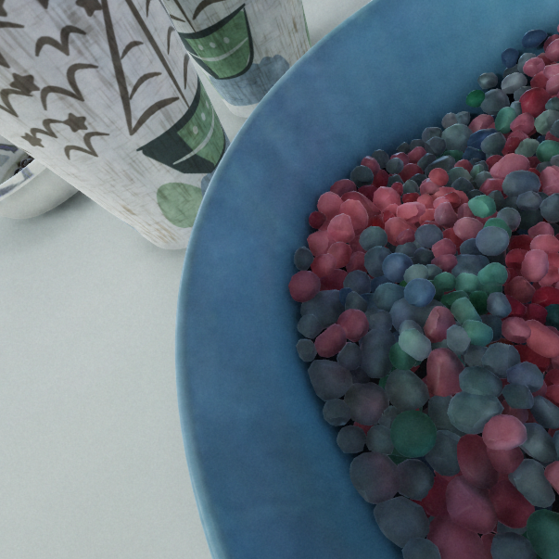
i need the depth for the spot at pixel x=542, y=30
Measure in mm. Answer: approximately 104 mm
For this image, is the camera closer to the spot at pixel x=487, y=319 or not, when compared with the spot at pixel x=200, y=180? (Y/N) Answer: Y
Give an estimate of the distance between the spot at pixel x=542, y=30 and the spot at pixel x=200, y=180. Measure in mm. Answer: approximately 123 mm
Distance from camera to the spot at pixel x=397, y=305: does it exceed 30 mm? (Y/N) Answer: Y
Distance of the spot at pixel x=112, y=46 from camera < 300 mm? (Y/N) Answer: Y
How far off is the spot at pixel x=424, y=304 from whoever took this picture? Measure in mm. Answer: approximately 77 mm
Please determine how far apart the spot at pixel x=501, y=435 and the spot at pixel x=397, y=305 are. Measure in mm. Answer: approximately 30 mm
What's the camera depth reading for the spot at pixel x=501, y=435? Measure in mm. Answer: approximately 60 mm
